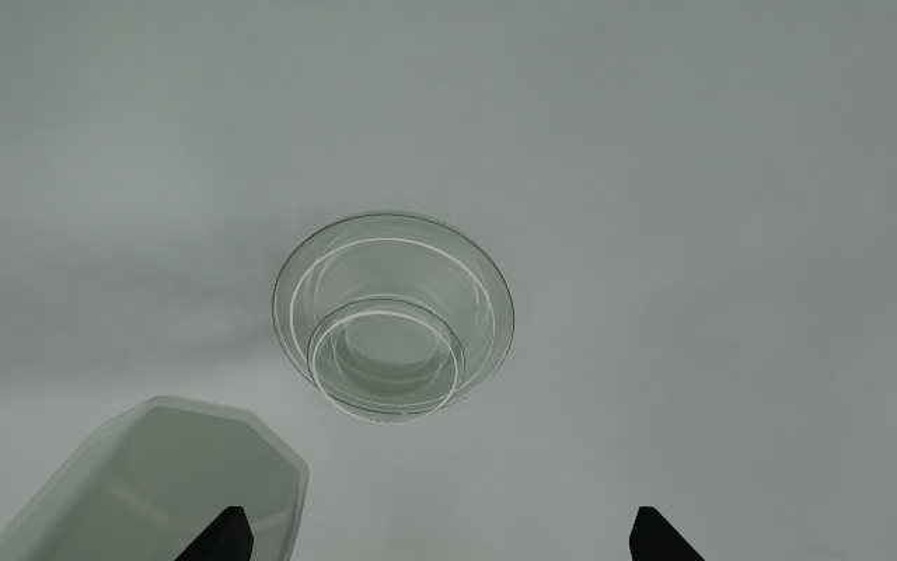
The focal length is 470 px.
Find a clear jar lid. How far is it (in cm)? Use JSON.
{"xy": [376, 321], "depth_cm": 15.5}
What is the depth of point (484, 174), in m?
0.179
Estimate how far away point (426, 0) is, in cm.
15.1
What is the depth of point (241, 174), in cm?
18.0
